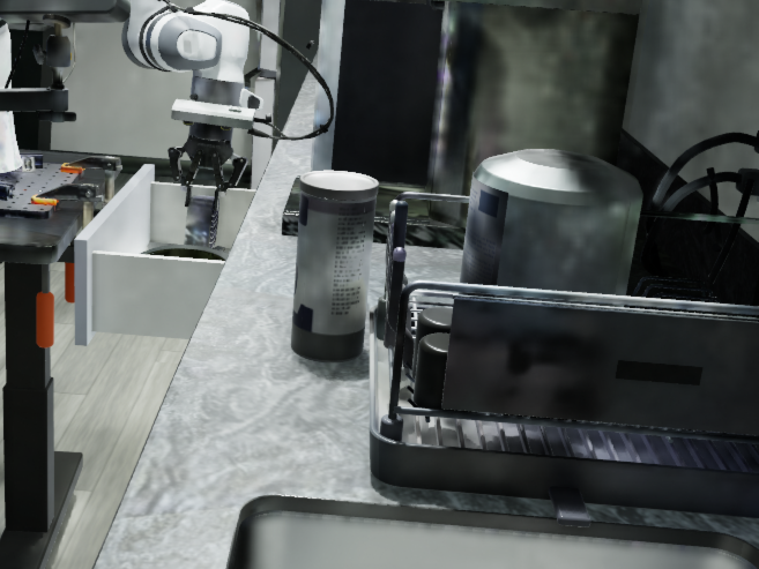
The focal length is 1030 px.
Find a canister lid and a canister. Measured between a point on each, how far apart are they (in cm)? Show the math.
Canister lid: at (317, 180), depth ≈ 100.6 cm
Canister: at (342, 257), depth ≈ 99.2 cm
Gap in the image plane ≈ 7.9 cm
Depth gap = 100.6 − 99.2 = 1.4 cm
Total distance = √(gap in the image plane² + depth gap²) = √(7.9² + 1.4²) = 8.0 cm
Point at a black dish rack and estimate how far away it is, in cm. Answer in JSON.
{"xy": [683, 384], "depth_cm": 77.5}
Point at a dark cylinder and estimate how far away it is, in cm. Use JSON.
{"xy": [434, 360], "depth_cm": 78.9}
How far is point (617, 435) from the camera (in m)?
0.895
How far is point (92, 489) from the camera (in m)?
2.272
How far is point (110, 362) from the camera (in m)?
2.895
